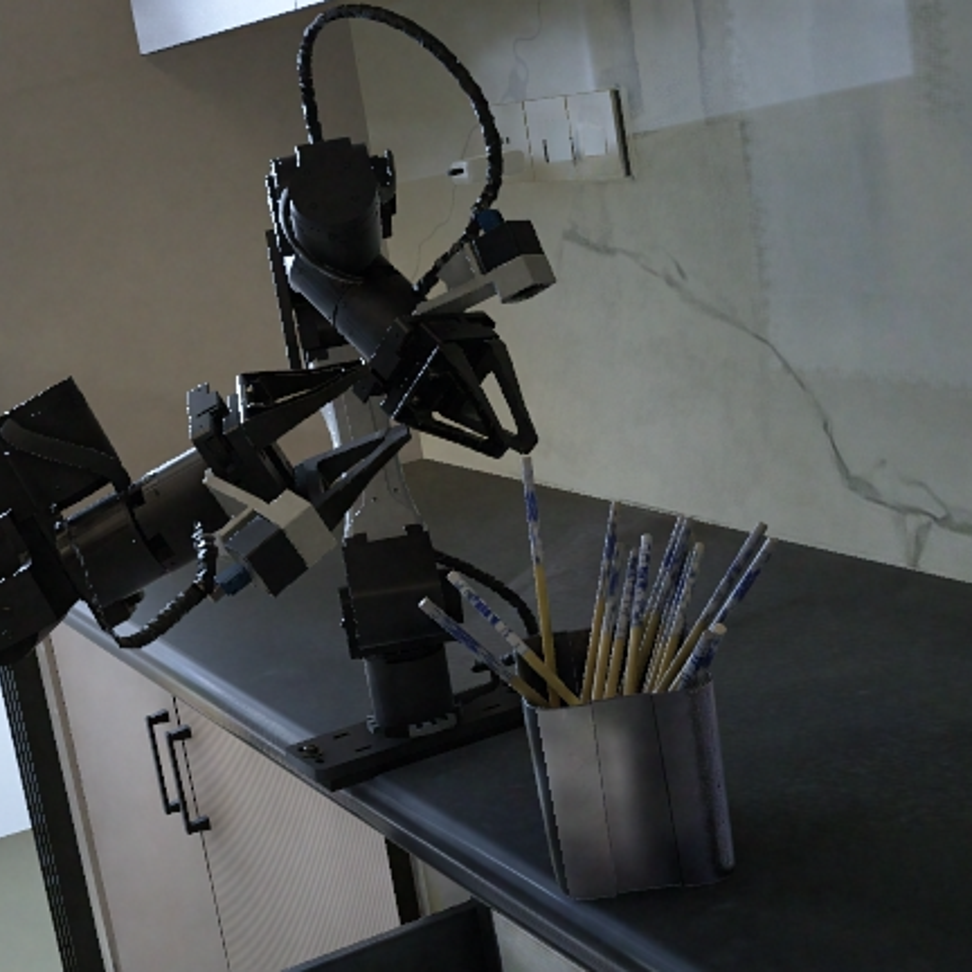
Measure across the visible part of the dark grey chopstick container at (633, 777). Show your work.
Physical size ≈ 10.9 cm
Edge pixels: (535, 777), (721, 750)
Size in the image = √((721 - 535)² + (777 - 750)²) = 188 px
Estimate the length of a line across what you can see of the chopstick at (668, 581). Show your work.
Physical size ≈ 11.3 cm
Edge pixels: (636, 673), (691, 517)
Size in the image = √((691 - 636)² + (673 - 517)²) = 165 px
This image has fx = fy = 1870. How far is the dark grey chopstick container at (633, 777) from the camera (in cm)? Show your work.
Depth = focal length × physical size / size in the image = 1870 × 10.9 / 188 = 108.4 cm
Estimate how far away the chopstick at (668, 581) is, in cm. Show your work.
Depth = focal length × physical size / size in the image = 1870 × 11.3 / 165 = 128.1 cm
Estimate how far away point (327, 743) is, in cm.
142.2
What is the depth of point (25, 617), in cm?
105.6
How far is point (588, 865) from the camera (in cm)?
111.4
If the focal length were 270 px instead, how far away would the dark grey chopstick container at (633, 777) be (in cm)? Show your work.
Depth = focal length × physical size / size in the image = 270 × 10.9 / 188 = 15.7 cm
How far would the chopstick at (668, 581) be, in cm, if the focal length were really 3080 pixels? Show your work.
Depth = focal length × physical size / size in the image = 3080 × 11.3 / 165 = 210.9 cm
